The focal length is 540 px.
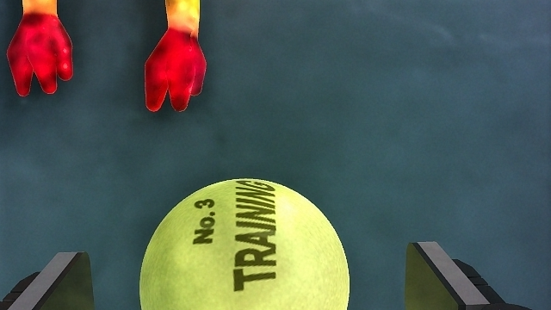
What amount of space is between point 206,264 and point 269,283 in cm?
1.8

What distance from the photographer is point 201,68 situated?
198 mm

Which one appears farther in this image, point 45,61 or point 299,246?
point 45,61

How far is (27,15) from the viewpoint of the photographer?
0.633 ft

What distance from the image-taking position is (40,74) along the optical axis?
0.631 feet

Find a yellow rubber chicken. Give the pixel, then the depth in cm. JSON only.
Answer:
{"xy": [185, 63], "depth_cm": 19.2}

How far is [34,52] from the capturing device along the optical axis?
0.624 feet

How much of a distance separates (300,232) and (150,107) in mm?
80

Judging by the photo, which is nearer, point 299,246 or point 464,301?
point 464,301

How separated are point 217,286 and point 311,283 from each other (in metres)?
0.026

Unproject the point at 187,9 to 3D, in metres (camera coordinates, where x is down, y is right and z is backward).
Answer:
(-0.052, -0.032, -0.193)

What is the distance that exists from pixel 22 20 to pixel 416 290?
0.162 meters

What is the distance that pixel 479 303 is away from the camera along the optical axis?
110 millimetres

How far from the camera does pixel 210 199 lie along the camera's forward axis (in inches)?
6.24

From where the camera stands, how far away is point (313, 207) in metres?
0.169

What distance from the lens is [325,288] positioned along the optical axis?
0.151 m

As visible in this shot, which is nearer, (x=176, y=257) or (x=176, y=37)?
(x=176, y=257)

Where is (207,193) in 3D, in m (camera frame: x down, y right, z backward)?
(0.012, -0.021, -0.163)
